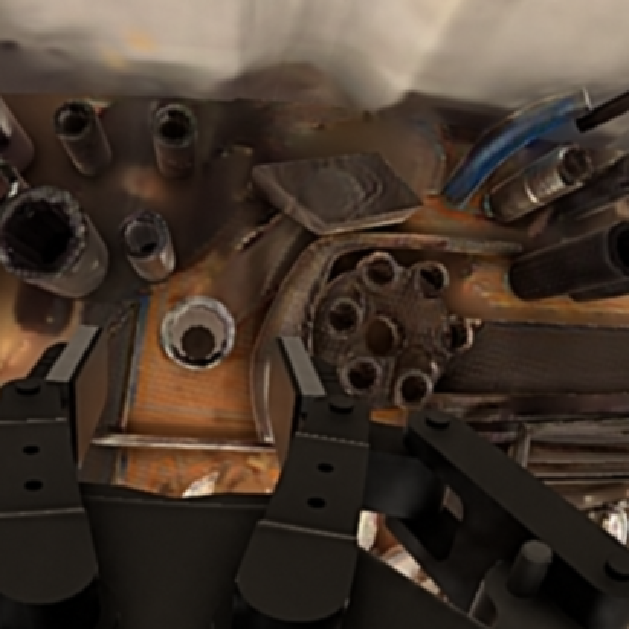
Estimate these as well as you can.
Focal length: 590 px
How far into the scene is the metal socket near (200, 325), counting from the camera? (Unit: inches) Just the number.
8.5
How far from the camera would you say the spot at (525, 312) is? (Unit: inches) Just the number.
10.4
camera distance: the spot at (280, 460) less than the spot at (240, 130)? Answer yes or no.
yes
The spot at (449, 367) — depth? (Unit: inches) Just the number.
9.7
